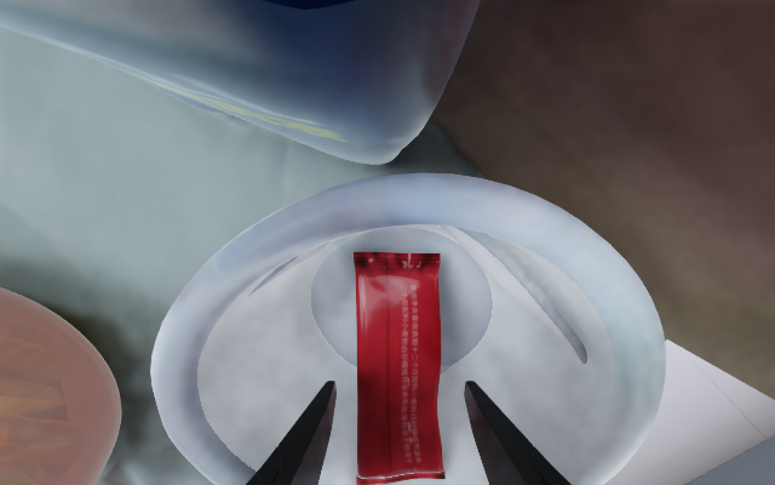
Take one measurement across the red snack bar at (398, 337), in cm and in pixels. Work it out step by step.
Actual size ≈ 12.3 cm
Opposite edges: (398, 253), (400, 481)
Apparent size = √((400 − 398)² + (481 − 253)²) = 228 px
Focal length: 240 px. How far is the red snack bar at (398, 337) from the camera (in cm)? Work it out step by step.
Depth = focal length × actual size / apparent size = 240 × 12.3 / 228 = 12.9 cm
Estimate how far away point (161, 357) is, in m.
0.08
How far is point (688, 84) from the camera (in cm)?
3.6
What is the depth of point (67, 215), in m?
0.15
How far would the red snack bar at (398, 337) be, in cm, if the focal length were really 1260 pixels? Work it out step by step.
Depth = focal length × actual size / apparent size = 1260 × 12.3 / 228 = 68.0 cm
